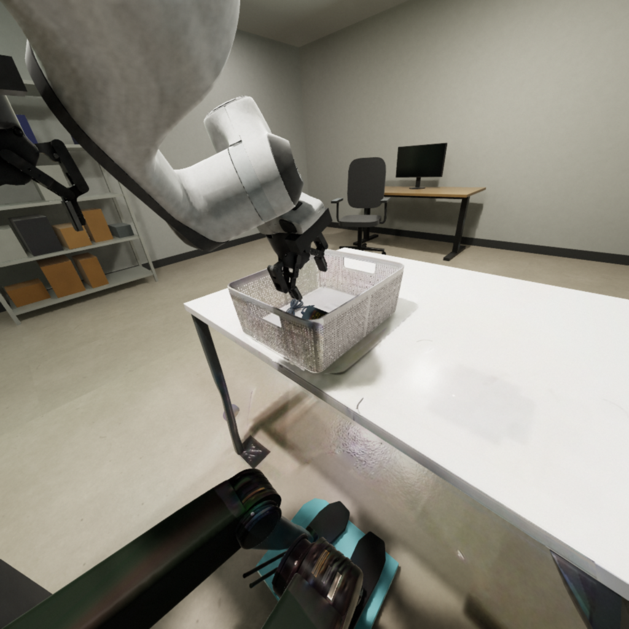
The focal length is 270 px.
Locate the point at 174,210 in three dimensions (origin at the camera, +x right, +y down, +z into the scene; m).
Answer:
(-0.146, -0.109, 0.284)

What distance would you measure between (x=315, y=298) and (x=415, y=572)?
35.54 inches

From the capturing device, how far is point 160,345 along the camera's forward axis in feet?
6.618

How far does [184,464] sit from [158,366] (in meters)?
0.827

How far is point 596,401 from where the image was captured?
1.455 feet

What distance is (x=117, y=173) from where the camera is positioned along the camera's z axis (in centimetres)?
21.0

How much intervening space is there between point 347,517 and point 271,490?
0.508m

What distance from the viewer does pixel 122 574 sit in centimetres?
43.8

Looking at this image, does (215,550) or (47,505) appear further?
(47,505)

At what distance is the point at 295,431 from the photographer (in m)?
1.306

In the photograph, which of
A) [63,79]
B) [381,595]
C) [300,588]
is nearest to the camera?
[63,79]

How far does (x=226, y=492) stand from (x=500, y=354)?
24.65 inches

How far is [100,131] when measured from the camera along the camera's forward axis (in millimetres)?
169

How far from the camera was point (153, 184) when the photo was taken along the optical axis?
0.236 m

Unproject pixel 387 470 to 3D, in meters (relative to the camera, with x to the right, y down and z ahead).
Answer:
(0.302, 0.642, 1.117)

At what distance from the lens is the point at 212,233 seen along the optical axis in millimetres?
341

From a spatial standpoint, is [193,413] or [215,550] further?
[193,413]
